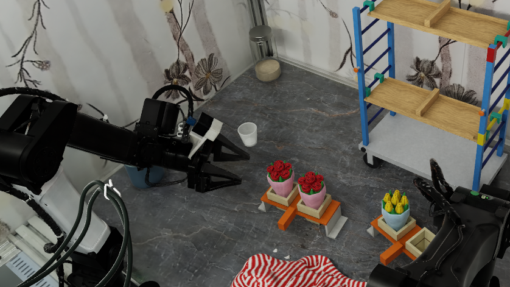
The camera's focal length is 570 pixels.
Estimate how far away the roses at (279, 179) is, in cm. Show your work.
Actual size ≈ 5.1 cm
Edges: (267, 179), (293, 179)
Size in the image = 293 − 267 = 26 px
Depth = focal length × actual size ÷ size in the image = 570 × 5.1 ÷ 26 = 111.8 cm
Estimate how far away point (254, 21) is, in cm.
159.0
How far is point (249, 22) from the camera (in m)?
1.588
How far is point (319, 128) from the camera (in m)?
1.361
